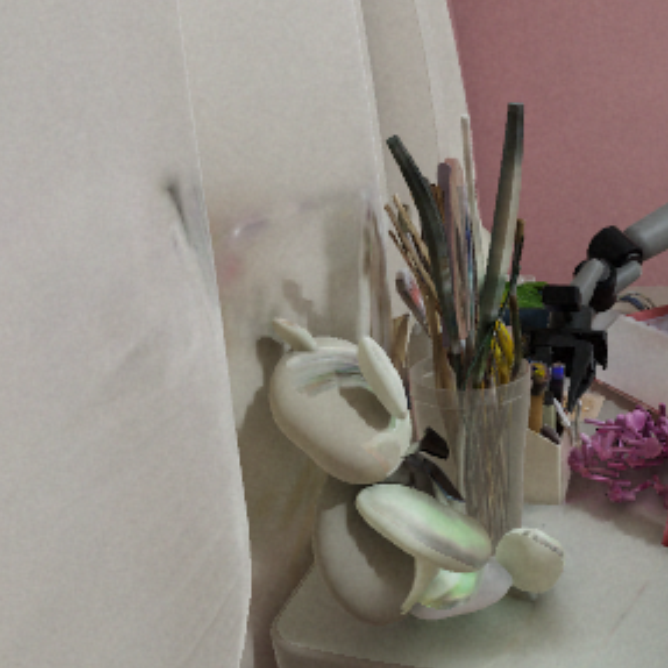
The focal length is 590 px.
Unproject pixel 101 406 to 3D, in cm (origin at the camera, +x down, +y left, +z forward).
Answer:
(2.7, 8.5, 20.5)

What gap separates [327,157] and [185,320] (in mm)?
250

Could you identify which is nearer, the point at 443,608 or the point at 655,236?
the point at 443,608

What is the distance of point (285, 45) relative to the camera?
1.340 feet

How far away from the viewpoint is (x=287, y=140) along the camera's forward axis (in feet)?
1.376

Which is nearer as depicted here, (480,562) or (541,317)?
(480,562)

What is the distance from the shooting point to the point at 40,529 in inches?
7.32

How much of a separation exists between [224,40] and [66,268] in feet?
0.834

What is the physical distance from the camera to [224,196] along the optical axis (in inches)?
15.11

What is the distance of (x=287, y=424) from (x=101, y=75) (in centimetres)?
24.1

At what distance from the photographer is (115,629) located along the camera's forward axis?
21.0 cm

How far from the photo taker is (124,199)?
211 mm

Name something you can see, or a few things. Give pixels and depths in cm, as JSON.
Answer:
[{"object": "sticks", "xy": [473, 299], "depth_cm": 45.2}]

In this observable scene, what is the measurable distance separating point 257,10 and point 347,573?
402 mm

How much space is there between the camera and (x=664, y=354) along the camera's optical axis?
788 millimetres

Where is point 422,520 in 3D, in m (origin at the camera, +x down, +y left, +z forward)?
(0.120, -0.058, 0.367)

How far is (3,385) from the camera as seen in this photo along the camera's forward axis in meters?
0.174

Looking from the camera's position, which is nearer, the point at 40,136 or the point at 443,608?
the point at 40,136
